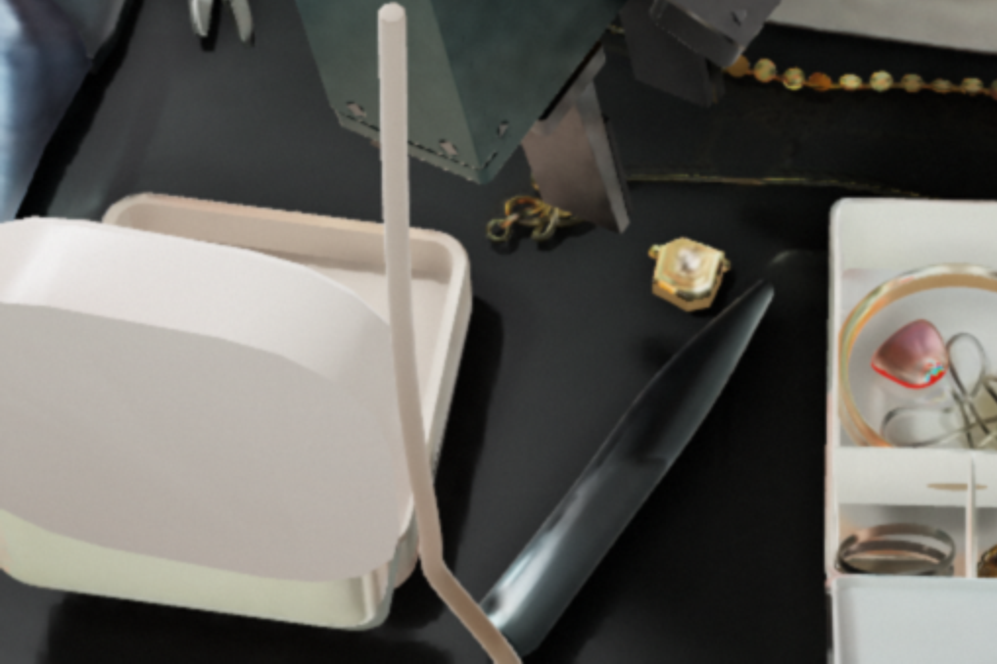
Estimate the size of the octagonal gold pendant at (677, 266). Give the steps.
Physical size: about 2.2 cm
Edges: (648, 251), (718, 288)
Size in the image = sqrt((718 - 648)^2 + (288 - 251)^2) = 79 px
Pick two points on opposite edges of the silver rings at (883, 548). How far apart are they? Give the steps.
Physical size: about 3.0 cm
Edges: (838, 547), (955, 551)
Size in the image = sqrt((955 - 838)^2 + (551 - 547)^2) = 117 px
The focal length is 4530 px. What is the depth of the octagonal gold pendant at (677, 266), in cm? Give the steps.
Depth = focal length * physical size / size in the image = 4530 * 2.2 / 79 = 126.2 cm
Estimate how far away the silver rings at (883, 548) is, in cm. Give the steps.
Depth = focal length * physical size / size in the image = 4530 * 3.0 / 117 = 116.2 cm
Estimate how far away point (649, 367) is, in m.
1.19
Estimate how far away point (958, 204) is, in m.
1.18
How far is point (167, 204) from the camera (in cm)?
119.0
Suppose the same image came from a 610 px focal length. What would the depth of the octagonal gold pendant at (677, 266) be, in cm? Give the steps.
Depth = focal length * physical size / size in the image = 610 * 2.2 / 79 = 17.0 cm
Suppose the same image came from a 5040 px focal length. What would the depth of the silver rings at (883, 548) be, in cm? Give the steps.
Depth = focal length * physical size / size in the image = 5040 * 3.0 / 117 = 129.2 cm
